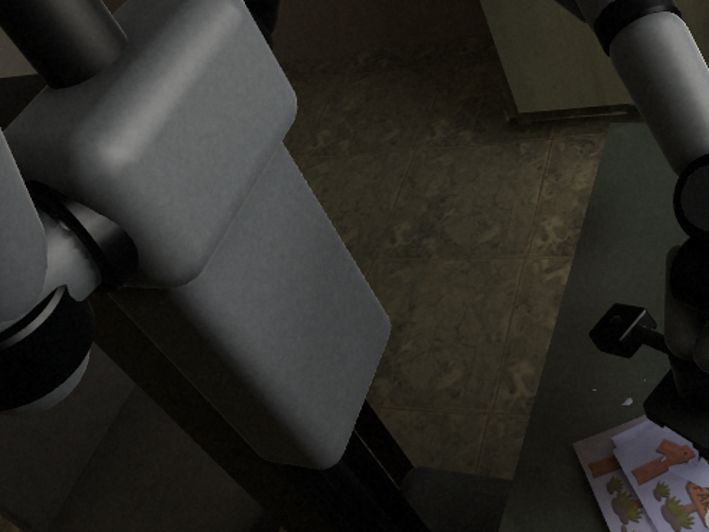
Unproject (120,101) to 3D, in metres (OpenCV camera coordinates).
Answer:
(-0.140, -0.100, 0.494)

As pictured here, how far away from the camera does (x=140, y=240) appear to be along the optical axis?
1.681 ft

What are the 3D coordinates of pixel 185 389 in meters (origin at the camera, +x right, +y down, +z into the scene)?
(-0.159, 0.115, 0.813)

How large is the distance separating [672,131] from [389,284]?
157.3 centimetres

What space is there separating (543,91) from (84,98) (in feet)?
5.63

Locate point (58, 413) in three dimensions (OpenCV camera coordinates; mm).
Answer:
(-481, 234, 1424)

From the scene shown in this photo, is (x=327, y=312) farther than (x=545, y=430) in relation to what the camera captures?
No

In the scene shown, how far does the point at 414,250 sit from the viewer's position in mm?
2152

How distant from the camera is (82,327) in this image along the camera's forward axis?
52.6 cm

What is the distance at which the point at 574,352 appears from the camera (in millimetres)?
844

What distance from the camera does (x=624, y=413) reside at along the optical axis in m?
0.78

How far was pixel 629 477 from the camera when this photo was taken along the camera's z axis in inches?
28.84

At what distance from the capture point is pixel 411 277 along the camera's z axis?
2.09 meters

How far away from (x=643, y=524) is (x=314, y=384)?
0.30 m

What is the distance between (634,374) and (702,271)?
0.886 ft

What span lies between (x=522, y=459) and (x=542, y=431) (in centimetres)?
3.3

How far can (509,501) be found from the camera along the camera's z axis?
2.543 feet

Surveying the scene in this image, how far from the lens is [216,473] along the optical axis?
52.66 inches

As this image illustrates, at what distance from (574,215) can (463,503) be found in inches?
33.89
